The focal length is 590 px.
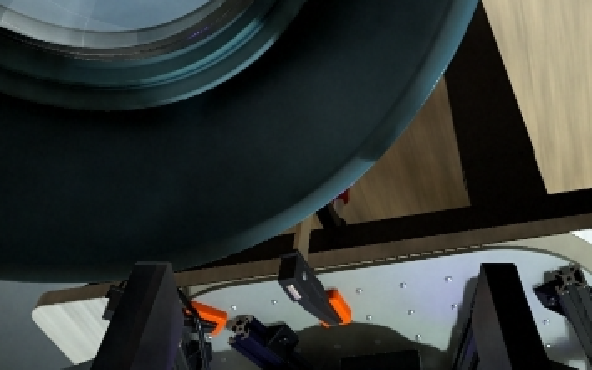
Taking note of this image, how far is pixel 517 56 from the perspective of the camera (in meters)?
1.221

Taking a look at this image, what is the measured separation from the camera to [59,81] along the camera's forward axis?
0.260m

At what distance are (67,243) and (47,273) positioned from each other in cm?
1.3

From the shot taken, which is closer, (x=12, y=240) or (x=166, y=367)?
(x=166, y=367)

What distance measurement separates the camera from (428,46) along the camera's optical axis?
0.154 metres

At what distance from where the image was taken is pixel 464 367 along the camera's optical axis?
560mm

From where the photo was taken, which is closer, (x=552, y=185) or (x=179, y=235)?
(x=179, y=235)

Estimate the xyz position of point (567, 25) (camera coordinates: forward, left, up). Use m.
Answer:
(1.161, -0.562, 0.328)

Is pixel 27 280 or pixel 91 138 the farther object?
pixel 91 138

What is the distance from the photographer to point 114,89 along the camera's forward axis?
0.259 meters

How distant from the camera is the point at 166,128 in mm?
256

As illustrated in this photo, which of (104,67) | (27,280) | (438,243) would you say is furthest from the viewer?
(438,243)

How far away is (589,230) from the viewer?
1.539 feet

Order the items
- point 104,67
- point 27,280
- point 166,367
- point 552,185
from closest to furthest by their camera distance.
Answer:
point 166,367 < point 27,280 < point 104,67 < point 552,185

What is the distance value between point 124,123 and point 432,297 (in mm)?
359

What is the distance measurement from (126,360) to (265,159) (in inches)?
4.55

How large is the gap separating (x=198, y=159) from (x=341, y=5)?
8.4 cm

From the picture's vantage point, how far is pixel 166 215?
0.768 ft

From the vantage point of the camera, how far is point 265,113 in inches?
9.08

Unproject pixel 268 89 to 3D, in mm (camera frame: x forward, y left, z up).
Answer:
(233, 11, 38)

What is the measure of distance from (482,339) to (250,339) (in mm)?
445

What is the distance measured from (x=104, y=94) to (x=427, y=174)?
1283 millimetres

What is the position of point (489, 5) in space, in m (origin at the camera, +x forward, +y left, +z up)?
(1.151, -0.392, 0.363)
